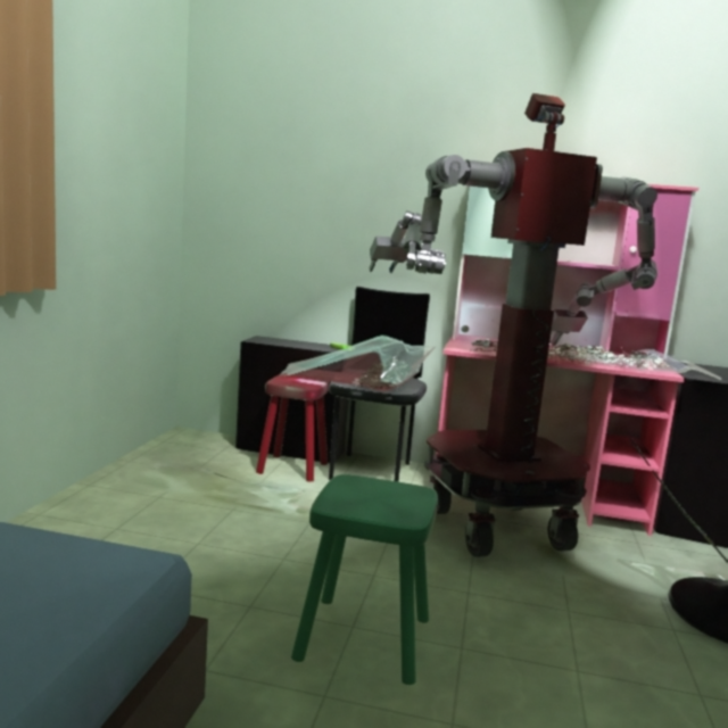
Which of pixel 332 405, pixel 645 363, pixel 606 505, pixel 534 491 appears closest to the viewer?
pixel 534 491

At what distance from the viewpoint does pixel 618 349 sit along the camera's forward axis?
9.792 feet

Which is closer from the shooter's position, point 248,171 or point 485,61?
point 485,61

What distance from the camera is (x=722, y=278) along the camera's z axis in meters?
2.88

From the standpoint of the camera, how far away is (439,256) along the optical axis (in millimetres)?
2260

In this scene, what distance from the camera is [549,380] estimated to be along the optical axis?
3068mm

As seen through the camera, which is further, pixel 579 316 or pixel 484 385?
pixel 484 385

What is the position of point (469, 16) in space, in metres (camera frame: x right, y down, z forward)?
(0.443, -1.464, 2.903)

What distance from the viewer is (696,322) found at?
2931 millimetres

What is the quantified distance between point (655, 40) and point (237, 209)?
6.323 ft

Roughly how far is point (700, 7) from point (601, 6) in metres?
0.38

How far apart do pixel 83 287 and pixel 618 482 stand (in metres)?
2.38

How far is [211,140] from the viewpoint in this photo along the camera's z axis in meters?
3.23

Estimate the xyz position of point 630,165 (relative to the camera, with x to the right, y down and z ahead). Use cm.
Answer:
(111.3, -82.8, 287.6)

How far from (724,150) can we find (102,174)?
247.0 centimetres

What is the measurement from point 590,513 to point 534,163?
1378 mm

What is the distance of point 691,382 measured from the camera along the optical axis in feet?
8.43

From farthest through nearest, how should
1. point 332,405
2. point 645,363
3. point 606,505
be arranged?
point 332,405
point 606,505
point 645,363

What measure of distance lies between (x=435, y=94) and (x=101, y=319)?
169.2 cm

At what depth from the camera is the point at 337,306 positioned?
3.24m

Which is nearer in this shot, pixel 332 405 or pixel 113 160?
pixel 113 160

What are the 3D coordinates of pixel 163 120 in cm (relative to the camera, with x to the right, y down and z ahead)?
(-88.4, -107.5, 303.5)

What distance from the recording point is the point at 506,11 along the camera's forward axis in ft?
9.42
